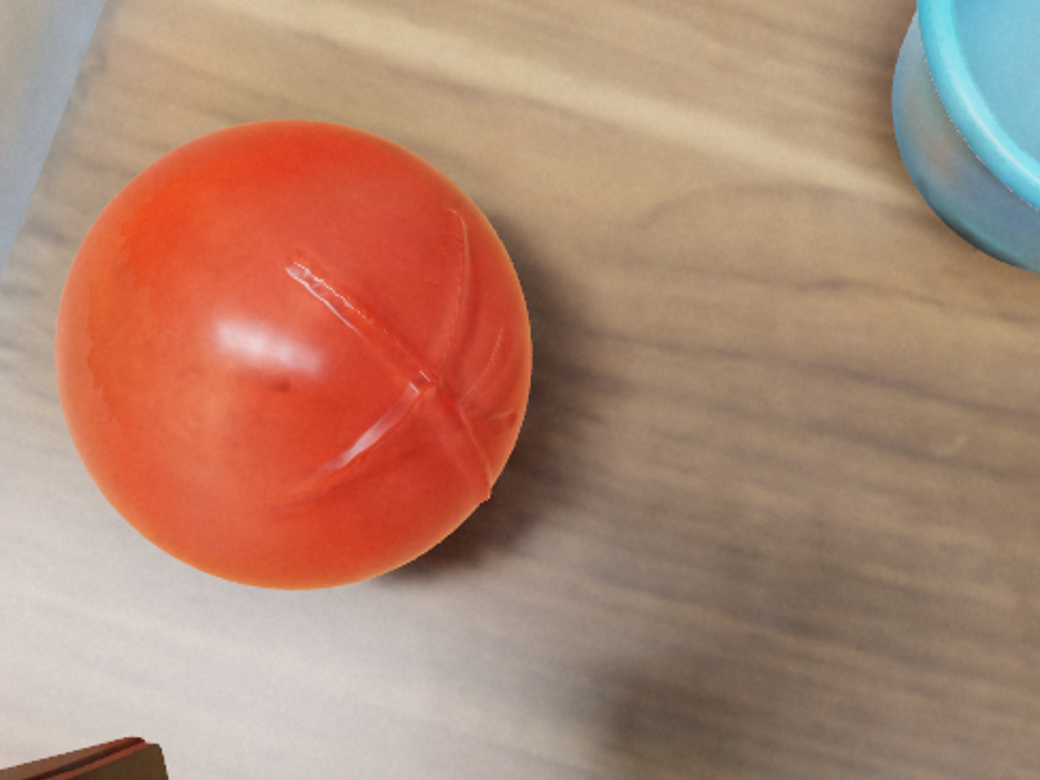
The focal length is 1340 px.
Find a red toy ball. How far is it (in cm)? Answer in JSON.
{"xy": [376, 316], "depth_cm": 16.1}
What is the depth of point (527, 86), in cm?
23.3
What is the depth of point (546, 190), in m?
0.230
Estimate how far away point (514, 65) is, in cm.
23.3
